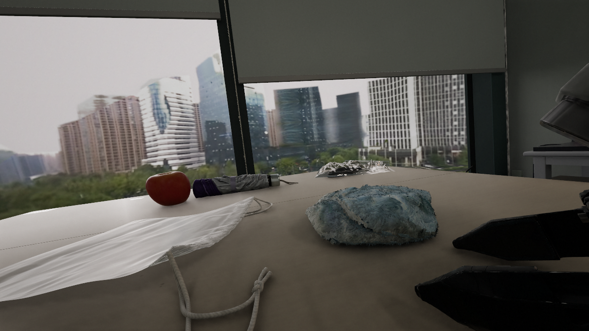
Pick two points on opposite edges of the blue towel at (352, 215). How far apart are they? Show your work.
True size ≈ 13.0 cm
Endpoints: (308, 217), (434, 213)
Size in the image = √((434 − 308)² + (217 − 213)²) = 126 px
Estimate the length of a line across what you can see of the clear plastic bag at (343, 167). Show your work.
True size ≈ 21.1 cm
Endpoints: (318, 170), (386, 164)
Size in the image = √((386 − 318)² + (170 − 164)²) = 68 px
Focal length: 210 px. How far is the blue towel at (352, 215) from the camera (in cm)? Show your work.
Distance = focal length × true size ÷ size in the image = 210 × 13.0 ÷ 126 = 21.7 cm
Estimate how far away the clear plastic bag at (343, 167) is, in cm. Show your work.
Distance = focal length × true size ÷ size in the image = 210 × 21.1 ÷ 68 = 65.2 cm
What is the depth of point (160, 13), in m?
0.873
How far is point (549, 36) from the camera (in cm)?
111.6
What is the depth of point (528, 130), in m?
1.246
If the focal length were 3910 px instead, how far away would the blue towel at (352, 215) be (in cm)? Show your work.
Distance = focal length × true size ÷ size in the image = 3910 × 13.0 ÷ 126 = 403.4 cm
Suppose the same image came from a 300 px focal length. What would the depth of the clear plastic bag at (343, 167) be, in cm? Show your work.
Distance = focal length × true size ÷ size in the image = 300 × 21.1 ÷ 68 = 93.1 cm
